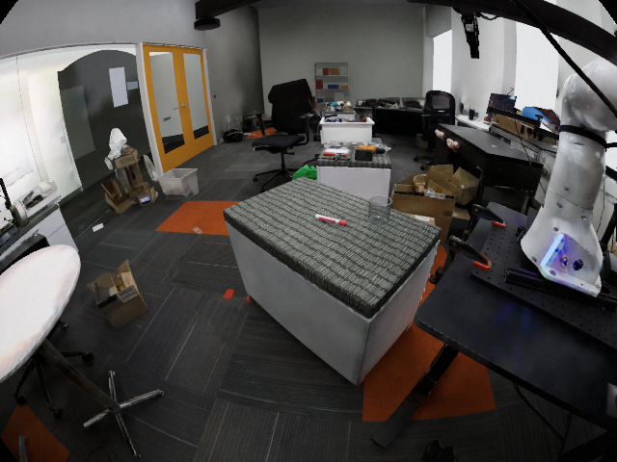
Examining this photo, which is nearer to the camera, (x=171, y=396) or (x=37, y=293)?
(x=37, y=293)

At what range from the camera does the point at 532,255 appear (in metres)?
0.364

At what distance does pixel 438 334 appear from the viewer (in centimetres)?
33.0

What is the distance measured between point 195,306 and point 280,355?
59.4 cm

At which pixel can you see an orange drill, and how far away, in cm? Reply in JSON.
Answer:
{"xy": [362, 155], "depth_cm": 153.9}

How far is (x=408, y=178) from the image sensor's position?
1941 mm

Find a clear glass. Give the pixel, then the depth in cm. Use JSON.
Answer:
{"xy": [375, 208], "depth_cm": 83.8}

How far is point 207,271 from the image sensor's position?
1582mm

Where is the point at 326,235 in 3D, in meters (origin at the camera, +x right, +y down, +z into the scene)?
(0.060, 0.014, 0.854)

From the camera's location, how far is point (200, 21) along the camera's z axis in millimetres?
200

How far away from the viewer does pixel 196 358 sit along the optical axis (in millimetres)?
1040

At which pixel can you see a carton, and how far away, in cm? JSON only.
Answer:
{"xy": [120, 295], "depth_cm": 110.8}

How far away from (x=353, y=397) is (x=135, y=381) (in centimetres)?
101.9

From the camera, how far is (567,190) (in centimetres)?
27.9

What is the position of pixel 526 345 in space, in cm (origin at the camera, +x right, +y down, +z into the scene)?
(34.4, 18.0, 27.0)

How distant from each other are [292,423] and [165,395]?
1.912 feet

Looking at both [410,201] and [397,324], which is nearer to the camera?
[397,324]

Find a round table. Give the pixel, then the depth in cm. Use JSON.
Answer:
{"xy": [41, 287], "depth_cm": 41.8}

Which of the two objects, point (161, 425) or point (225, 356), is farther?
point (225, 356)

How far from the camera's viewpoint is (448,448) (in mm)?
579

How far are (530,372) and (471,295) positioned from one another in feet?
0.585
